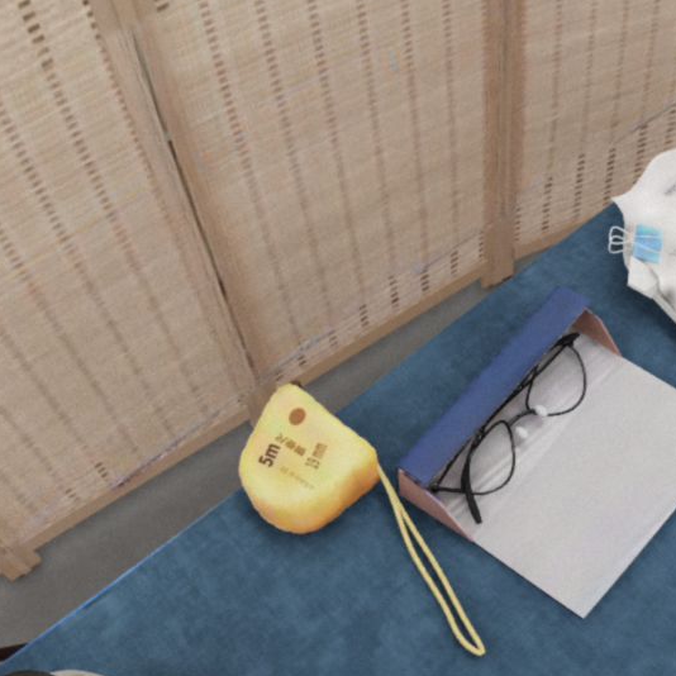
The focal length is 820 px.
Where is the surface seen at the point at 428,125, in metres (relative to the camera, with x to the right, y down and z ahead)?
(0.126, -0.302, 1.137)

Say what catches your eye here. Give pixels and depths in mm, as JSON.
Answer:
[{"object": "yellow tape measure", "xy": [310, 443], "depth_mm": 447}]

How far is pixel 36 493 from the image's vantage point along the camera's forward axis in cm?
117.8

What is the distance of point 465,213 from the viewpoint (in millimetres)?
1319

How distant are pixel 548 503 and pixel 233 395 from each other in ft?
2.949

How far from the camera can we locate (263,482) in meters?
0.437

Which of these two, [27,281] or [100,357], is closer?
[27,281]

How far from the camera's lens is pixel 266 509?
0.435 m

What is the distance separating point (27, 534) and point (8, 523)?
0.052 m

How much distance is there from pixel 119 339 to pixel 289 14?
0.478 metres

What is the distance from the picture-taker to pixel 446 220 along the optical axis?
1305mm

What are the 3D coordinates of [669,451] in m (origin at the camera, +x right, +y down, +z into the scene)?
(0.192, 0.066, 0.447)

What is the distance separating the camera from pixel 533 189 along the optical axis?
135.9 cm

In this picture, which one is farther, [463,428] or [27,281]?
[27,281]

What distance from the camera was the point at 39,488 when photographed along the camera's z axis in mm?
1176

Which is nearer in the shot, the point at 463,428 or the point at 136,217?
the point at 463,428

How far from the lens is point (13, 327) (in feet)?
3.173

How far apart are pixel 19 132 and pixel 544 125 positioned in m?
0.812
